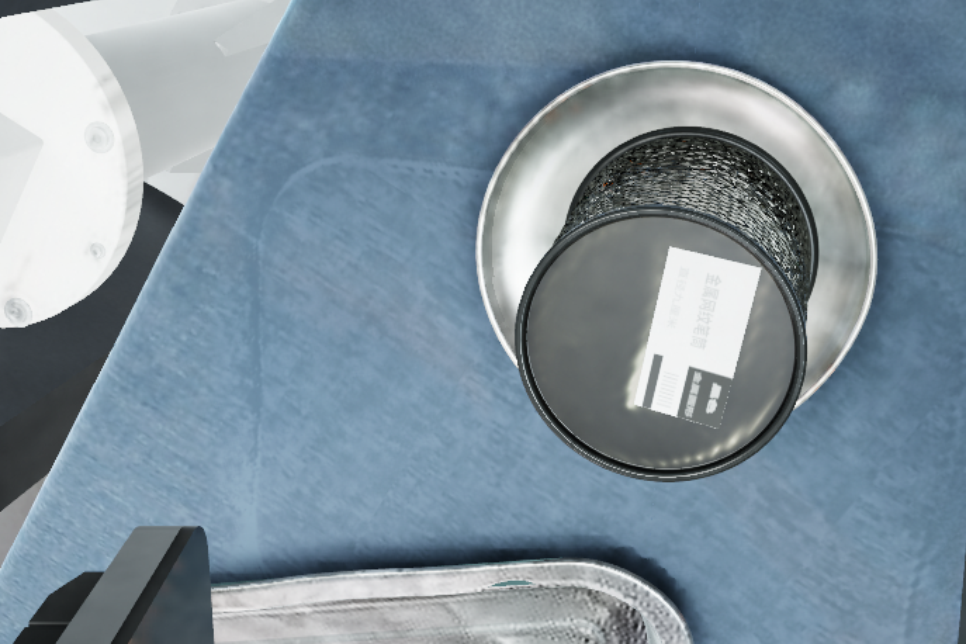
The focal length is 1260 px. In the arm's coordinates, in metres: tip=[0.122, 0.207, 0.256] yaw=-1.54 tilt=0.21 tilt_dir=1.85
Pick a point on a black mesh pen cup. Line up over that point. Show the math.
Black mesh pen cup: pixel (605, 321)
Where the gripper would land: (732, 115)
Gap right in the picture ~ -0.028 m
Gap up in the picture ~ -0.041 m
Picture right, in the arm's axes = (cos(yaw), sin(yaw)) = (cos(-1.54), sin(-1.54)) = (0.031, -1.000)
Picture up, in the arm's axes = (-sin(yaw), cos(yaw)) = (1.000, 0.031)
Move = gap right * picture right + gap up * picture up = -0.028 * (0.031, -1.000) + (-0.041) * (1.000, 0.031) = (-0.042, 0.027) m
Target = tip + move = (0.122, 0.207) + (-0.042, 0.027) = (0.080, 0.234) m
Distance to move = sqrt((-0.042)**2 + 0.027**2) = 0.050 m
Already lined up (within 0.02 m)? 0.050 >= 0.02, so no
